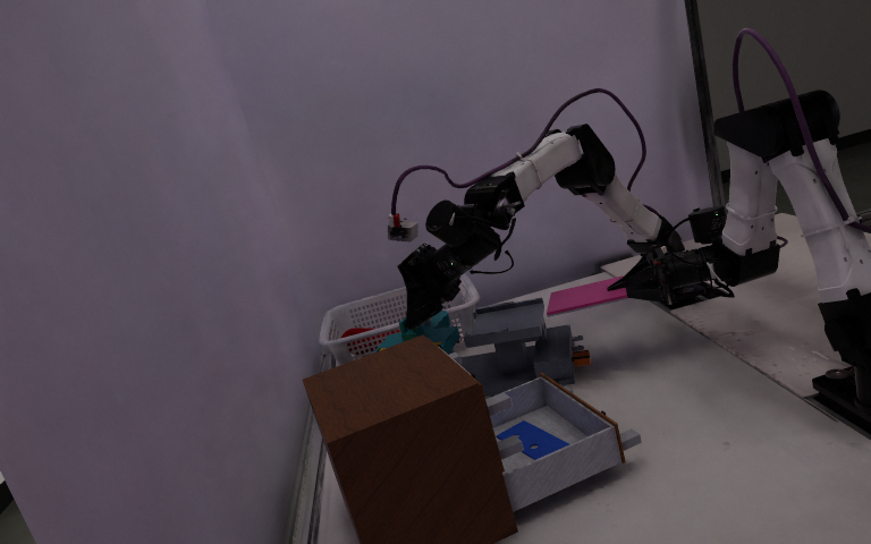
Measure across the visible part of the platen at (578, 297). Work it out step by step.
Real size ≈ 12.8 cm
Edges: (547, 305), (623, 287)
Apparent size = √((623 − 547)² + (305 − 287)²) = 78 px
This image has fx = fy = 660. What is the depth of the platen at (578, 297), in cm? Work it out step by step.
Distance = focal length × real size ÷ apparent size = 660 × 12.8 ÷ 78 = 108.3 cm
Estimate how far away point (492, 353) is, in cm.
132.2
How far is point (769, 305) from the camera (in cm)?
121.9
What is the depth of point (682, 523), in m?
0.748
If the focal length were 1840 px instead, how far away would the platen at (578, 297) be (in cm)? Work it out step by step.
Distance = focal length × real size ÷ apparent size = 1840 × 12.8 ÷ 78 = 301.9 cm
